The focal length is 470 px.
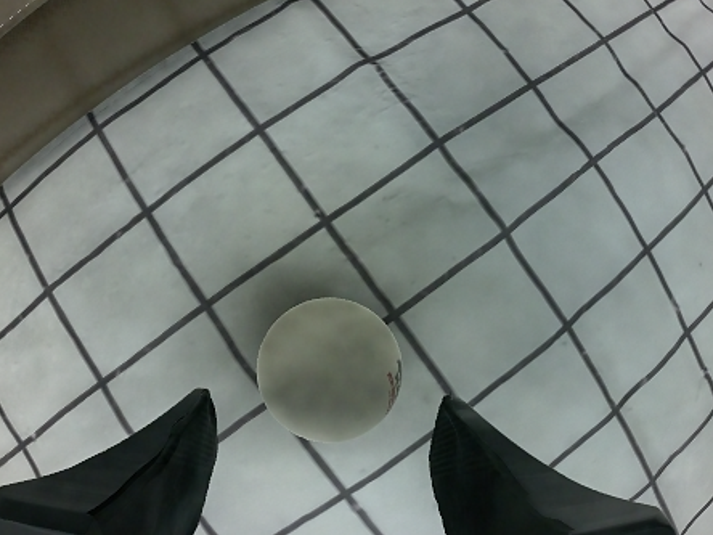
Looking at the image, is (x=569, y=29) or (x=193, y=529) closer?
(x=193, y=529)

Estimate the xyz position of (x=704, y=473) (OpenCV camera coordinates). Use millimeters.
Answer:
(154, 87, 152)

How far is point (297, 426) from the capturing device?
0.112 meters

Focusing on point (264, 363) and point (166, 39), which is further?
point (166, 39)

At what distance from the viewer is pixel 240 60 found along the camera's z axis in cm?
15.6

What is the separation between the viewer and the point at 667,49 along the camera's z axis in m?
0.169

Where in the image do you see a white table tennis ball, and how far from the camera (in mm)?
[312, 349], 109 mm

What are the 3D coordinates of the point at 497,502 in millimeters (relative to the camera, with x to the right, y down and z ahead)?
(26, 43, 76)

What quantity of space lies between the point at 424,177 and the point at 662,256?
0.330 ft

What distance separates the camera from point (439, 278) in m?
0.152

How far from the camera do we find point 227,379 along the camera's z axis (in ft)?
0.471

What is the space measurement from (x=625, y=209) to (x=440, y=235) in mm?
76

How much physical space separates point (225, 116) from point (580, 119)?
13.2cm

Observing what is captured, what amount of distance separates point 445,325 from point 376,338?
0.044 metres

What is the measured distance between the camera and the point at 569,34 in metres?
0.166

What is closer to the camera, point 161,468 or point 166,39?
point 161,468

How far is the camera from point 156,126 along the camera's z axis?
0.498 feet

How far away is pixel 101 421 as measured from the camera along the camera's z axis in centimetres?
13.9
